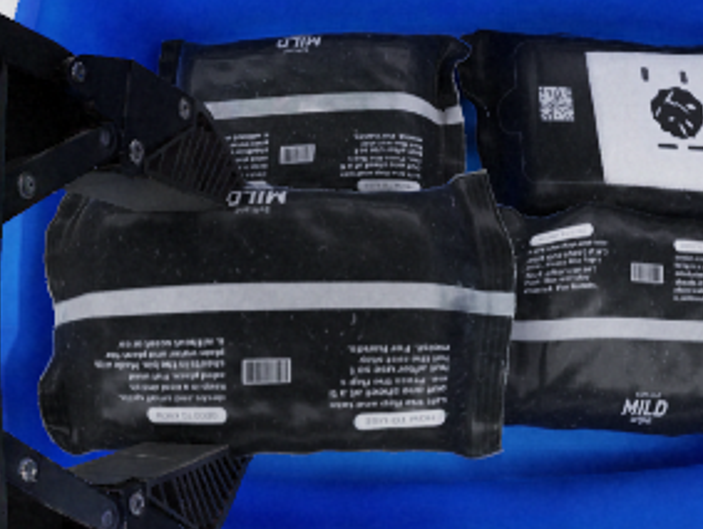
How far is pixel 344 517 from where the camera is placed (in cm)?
21.4

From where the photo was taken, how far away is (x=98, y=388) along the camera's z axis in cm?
17.2

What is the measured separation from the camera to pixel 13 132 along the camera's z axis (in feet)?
0.367

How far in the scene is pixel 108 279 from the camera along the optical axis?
6.84 inches

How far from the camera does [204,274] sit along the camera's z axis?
171mm

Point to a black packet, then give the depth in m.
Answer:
[413, 301], 0.167 m

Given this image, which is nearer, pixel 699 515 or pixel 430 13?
pixel 699 515

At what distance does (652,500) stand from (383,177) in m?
0.152

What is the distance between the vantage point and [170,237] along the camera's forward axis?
17.4 centimetres

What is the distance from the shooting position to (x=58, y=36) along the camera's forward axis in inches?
8.44

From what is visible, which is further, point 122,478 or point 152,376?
point 152,376

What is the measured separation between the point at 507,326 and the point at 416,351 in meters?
0.032

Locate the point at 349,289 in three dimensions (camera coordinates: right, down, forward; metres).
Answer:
(-0.001, 0.006, 0.167)

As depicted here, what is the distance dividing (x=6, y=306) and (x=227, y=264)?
9.1 centimetres

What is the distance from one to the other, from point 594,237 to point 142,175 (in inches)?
5.96

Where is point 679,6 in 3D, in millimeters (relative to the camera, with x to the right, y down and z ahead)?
(127, -109, 227)

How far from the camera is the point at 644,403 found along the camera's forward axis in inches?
8.30

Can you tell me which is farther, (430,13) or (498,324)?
(430,13)
